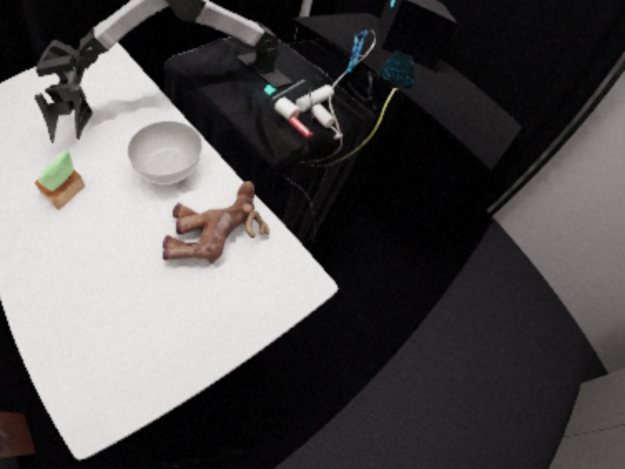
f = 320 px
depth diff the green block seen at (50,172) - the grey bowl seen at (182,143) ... -9.0 inches.
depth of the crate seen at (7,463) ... 23.3 inches.
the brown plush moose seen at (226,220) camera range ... 23.2 inches.
